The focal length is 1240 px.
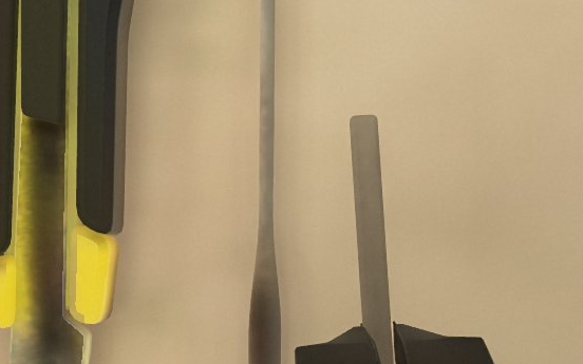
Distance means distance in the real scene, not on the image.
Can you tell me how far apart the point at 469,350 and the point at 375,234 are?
4.0 centimetres

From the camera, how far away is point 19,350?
0.921ft

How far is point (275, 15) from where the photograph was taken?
292 mm

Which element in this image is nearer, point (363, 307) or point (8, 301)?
point (363, 307)

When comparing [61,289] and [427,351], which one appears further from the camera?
[61,289]

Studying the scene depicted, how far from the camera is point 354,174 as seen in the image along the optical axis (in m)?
0.225

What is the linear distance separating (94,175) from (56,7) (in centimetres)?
3.9

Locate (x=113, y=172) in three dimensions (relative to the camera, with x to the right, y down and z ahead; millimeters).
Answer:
(-40, -2, 281)

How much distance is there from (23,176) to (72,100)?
2.1 cm

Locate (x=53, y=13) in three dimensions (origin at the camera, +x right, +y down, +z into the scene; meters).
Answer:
(-0.054, -0.039, 0.281)

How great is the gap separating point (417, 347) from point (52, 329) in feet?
0.377

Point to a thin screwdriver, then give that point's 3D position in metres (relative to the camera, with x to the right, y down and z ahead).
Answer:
(259, 357), at (-0.007, 0.040, 0.284)

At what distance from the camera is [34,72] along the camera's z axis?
280 mm

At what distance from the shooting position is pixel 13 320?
28.1 centimetres

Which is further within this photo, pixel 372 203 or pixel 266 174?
pixel 266 174

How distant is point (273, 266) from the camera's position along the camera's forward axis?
0.940 feet

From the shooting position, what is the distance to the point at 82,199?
0.279m

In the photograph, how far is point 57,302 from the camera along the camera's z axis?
0.281 metres
